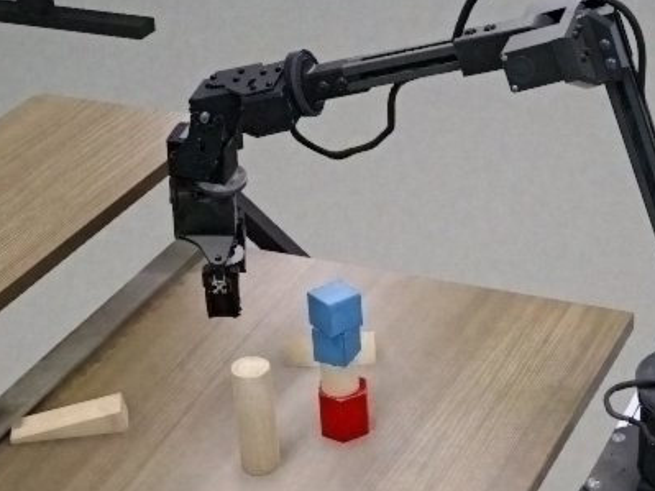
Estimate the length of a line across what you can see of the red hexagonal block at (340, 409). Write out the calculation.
Physical size: about 3.8 cm
Edges: (320, 411), (369, 408)
Size in the image = sqrt((369 - 320)^2 + (411 - 408)^2) = 49 px
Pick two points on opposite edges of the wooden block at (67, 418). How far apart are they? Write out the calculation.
Physical size: about 9.3 cm
Edges: (11, 426), (127, 411)
Size in the image = sqrt((127 - 11)^2 + (426 - 411)^2) = 117 px
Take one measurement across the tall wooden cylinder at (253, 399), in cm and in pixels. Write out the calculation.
Physical size: about 9.5 cm
Edges: (249, 356), (262, 476)
Size in the image = sqrt((262 - 249)^2 + (476 - 356)^2) = 121 px
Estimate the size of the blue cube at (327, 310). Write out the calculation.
Physical size: about 4.5 cm
Edges: (308, 318), (361, 298)
Size in the image = sqrt((361 - 308)^2 + (318 - 298)^2) = 57 px
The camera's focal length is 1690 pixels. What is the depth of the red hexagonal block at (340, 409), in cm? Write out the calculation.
Distance = focal length * physical size / size in the image = 1690 * 3.8 / 49 = 131.1 cm
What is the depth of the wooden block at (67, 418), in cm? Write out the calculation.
Distance = focal length * physical size / size in the image = 1690 * 9.3 / 117 = 134.3 cm
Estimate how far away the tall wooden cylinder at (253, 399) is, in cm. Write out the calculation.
Distance = focal length * physical size / size in the image = 1690 * 9.5 / 121 = 132.7 cm
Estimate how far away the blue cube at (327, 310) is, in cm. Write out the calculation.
Distance = focal length * physical size / size in the image = 1690 * 4.5 / 57 = 133.4 cm
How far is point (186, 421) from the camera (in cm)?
136.4
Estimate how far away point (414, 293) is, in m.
1.539
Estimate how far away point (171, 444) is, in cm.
133.5
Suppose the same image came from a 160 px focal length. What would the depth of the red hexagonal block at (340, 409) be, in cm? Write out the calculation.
Distance = focal length * physical size / size in the image = 160 * 3.8 / 49 = 12.4 cm
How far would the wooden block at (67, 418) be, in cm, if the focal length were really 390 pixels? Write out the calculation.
Distance = focal length * physical size / size in the image = 390 * 9.3 / 117 = 31.0 cm
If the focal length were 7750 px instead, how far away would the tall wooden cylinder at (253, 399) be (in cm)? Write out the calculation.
Distance = focal length * physical size / size in the image = 7750 * 9.5 / 121 = 608.5 cm
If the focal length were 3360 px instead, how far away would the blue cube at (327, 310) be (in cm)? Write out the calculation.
Distance = focal length * physical size / size in the image = 3360 * 4.5 / 57 = 265.3 cm
